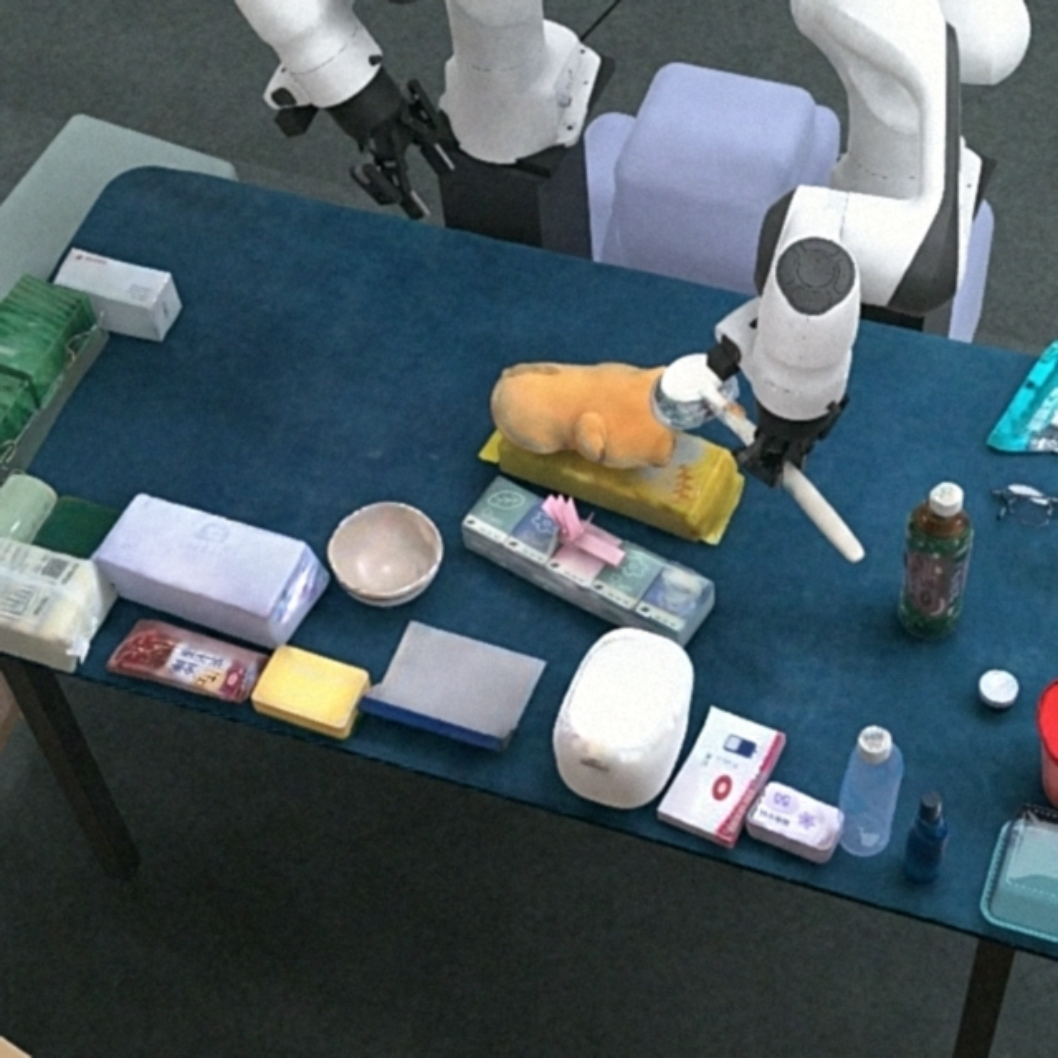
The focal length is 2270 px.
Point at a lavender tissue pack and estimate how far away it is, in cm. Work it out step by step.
Position in the image: (202, 586)
Edges: (109, 535), (313, 603)
Apparent size = √((313 − 109)² + (603 − 535)²) = 215 px
True size ≈ 22.9 cm
Depth = focal length × true size / apparent size = 2270 × 22.9 / 215 = 241.8 cm
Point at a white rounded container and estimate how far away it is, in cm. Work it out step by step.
Position in the image: (599, 743)
Edges: (596, 801), (652, 633)
Apparent size = √((652 − 596)² + (801 − 633)²) = 177 px
True size ≈ 17.5 cm
Depth = focal length × true size / apparent size = 2270 × 17.5 / 177 = 224.4 cm
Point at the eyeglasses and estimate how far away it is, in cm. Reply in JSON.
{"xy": [1030, 511], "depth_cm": 244.8}
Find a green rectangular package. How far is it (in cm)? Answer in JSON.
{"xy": [43, 417], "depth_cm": 258.6}
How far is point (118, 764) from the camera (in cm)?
322.3
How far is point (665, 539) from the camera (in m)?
2.46
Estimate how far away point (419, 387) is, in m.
2.61
